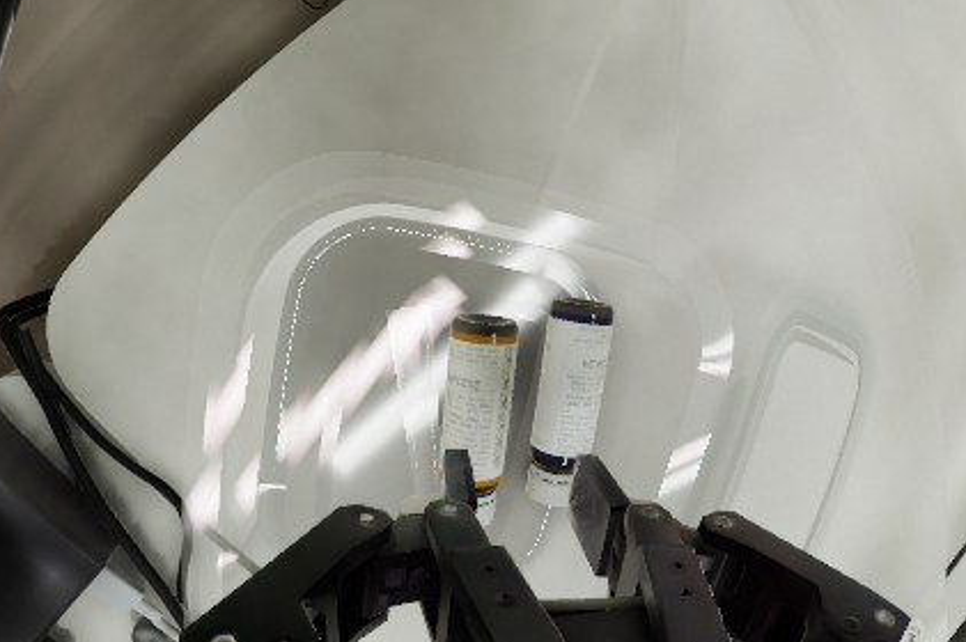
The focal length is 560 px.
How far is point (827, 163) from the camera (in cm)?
21.4
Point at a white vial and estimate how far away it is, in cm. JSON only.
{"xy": [476, 420], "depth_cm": 19.3}
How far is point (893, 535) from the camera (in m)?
0.293
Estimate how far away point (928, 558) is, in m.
0.314
